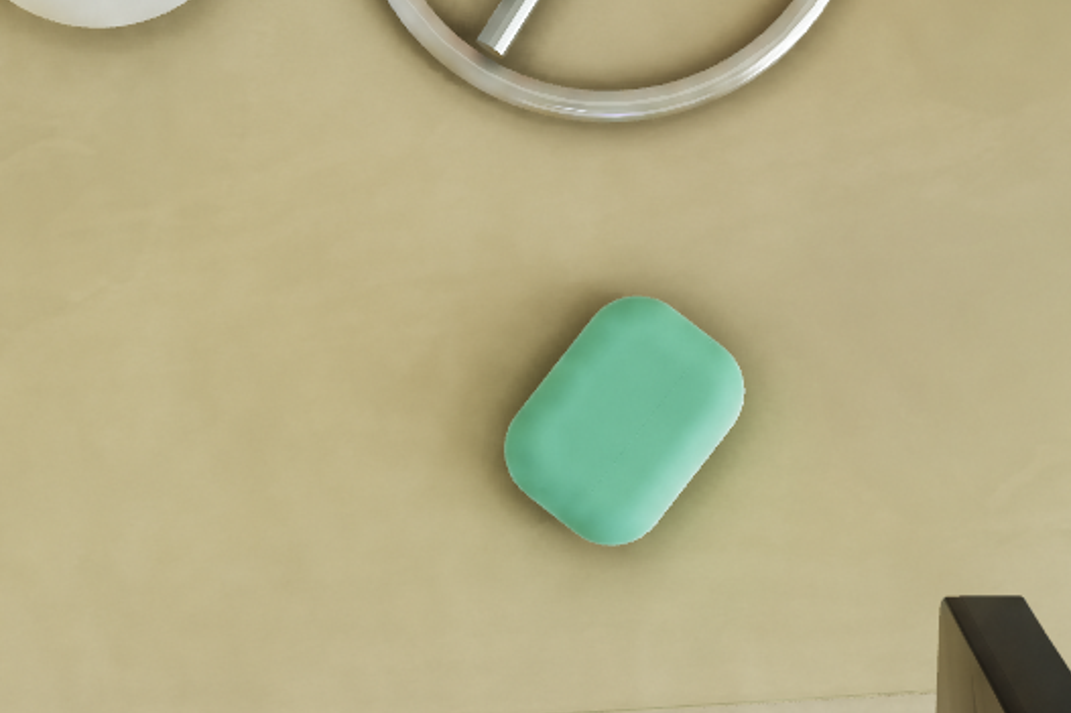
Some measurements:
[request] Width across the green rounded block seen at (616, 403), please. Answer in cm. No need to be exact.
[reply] Around 6 cm
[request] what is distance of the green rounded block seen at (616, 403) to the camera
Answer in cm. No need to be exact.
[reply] Around 55 cm
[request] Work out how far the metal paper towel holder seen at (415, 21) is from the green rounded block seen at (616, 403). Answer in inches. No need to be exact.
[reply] Around 5 in
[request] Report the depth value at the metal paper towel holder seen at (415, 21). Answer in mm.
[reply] Around 574 mm
